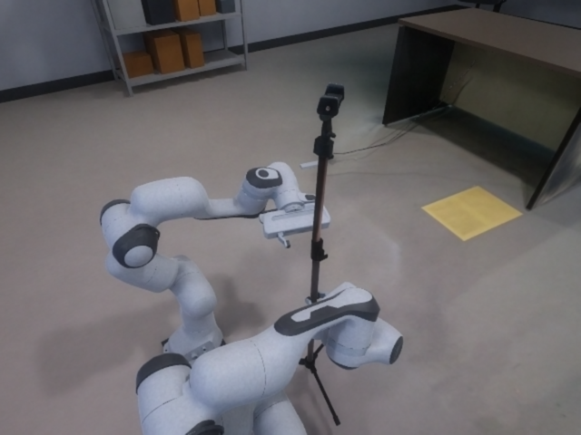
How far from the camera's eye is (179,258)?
3.965 feet

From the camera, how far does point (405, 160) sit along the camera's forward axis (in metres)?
2.460

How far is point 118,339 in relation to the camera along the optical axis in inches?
56.84

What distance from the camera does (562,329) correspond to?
4.843ft

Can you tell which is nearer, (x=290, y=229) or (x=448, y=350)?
(x=290, y=229)

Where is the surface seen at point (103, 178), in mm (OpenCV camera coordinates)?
(-1173, -248, 2306)

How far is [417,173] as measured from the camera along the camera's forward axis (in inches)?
92.23

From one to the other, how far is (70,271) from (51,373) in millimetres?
518

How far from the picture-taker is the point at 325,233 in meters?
1.913

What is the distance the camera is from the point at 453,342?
4.703 ft

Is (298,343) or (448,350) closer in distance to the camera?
(298,343)

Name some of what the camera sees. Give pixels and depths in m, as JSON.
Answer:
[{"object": "dark tripod", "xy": [325, 112], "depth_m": 0.653}]

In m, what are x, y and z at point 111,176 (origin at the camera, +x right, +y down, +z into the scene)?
(-1.135, -0.262, 2.322)

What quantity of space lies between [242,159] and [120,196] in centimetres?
79.9

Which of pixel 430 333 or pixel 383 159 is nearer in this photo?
pixel 430 333

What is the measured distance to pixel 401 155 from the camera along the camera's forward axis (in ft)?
8.249

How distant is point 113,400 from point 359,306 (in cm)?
100.5

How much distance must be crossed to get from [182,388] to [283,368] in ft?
0.584
